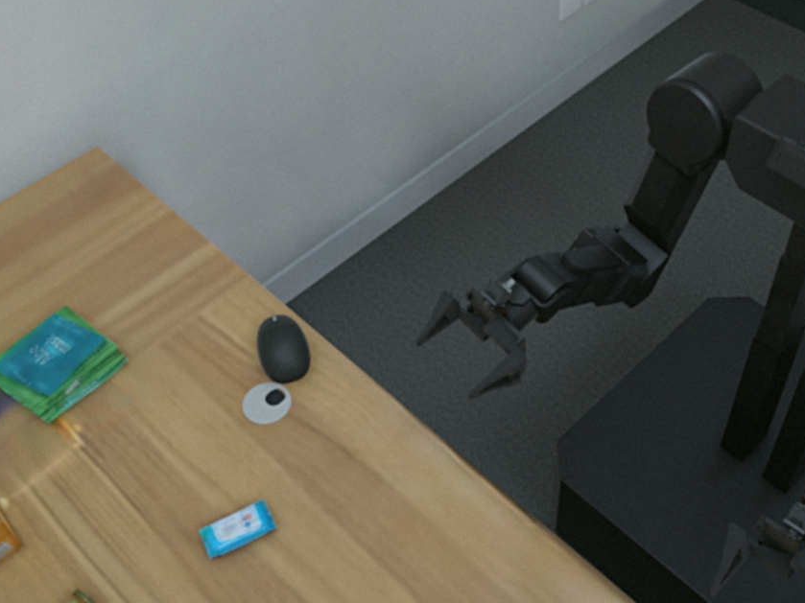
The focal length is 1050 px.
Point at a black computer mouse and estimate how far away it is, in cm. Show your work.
Pixel: (281, 358)
Edges: (258, 357), (306, 340)
Span in the image = sqrt((306 - 258)^2 + (357 - 340)^2) = 51 px
Physical span ≈ 7.4 cm
Distance from the camera = focal length * physical span / span in the image = 1050 * 7.4 / 51 = 152.4 cm
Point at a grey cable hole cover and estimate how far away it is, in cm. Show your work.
Pixel: (250, 409)
Edges: (242, 403), (290, 403)
Span in the image = 290 - 242 = 48 px
Physical span ≈ 6.8 cm
Distance from the camera = focal length * physical span / span in the image = 1050 * 6.8 / 48 = 148.8 cm
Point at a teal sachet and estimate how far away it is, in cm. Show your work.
Pixel: (51, 344)
Edges: (19, 382), (75, 323)
Span in the image = sqrt((75 - 19)^2 + (382 - 323)^2) = 81 px
Physical span ≈ 11.6 cm
Distance from the camera = focal length * physical span / span in the image = 1050 * 11.6 / 81 = 150.4 cm
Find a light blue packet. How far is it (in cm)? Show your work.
Pixel: (239, 530)
Edges: (205, 544), (270, 513)
Span in the image = sqrt((270 - 205)^2 + (544 - 513)^2) = 72 px
Physical span ≈ 8.9 cm
Distance from the camera = focal length * physical span / span in the image = 1050 * 8.9 / 72 = 129.8 cm
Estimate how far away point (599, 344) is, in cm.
246.9
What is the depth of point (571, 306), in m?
1.50
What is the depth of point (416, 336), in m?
2.50
